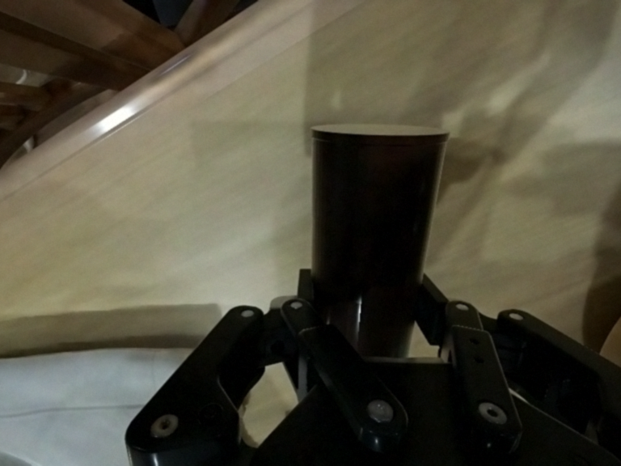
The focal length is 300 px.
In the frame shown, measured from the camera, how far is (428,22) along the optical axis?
5.91 inches

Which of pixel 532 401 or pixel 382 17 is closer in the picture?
pixel 532 401

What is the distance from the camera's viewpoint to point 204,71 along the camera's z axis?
0.160 meters

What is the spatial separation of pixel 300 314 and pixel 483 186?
0.146 meters

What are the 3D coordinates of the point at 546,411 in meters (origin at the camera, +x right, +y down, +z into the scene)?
(0.080, 0.061, 0.101)

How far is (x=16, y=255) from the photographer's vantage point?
0.204 m

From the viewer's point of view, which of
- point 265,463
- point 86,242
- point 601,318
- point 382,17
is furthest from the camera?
point 601,318

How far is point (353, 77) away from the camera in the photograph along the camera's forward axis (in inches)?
6.32

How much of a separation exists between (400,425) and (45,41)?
37.0 centimetres

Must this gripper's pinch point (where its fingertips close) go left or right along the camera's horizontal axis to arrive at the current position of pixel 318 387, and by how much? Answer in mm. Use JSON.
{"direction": "left", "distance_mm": 25}

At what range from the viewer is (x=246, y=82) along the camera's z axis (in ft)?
0.530

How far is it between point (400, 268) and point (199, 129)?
0.133 metres

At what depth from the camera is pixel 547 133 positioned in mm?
172

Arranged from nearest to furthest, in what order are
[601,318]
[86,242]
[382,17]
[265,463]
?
[265,463] → [382,17] → [86,242] → [601,318]

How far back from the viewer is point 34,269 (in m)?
0.209

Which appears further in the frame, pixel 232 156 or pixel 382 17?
pixel 232 156

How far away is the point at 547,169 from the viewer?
0.181 meters

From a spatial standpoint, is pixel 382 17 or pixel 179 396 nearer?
pixel 179 396

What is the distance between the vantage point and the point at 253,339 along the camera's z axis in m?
0.111

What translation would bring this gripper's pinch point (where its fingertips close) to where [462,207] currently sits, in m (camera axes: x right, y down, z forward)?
(0.070, -0.045, 0.021)

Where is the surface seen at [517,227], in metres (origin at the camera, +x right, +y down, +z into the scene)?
(0.138, -0.004, 0.197)

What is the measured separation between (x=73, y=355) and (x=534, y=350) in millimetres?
268

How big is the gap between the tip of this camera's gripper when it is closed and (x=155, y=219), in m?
0.134

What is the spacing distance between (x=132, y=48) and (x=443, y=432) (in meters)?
0.345

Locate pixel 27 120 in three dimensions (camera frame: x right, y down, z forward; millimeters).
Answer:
(-363, -145, 392)

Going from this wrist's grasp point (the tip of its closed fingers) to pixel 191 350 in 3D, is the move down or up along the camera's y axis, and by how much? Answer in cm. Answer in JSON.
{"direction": "down", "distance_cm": 5.4}

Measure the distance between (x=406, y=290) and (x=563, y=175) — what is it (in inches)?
5.59
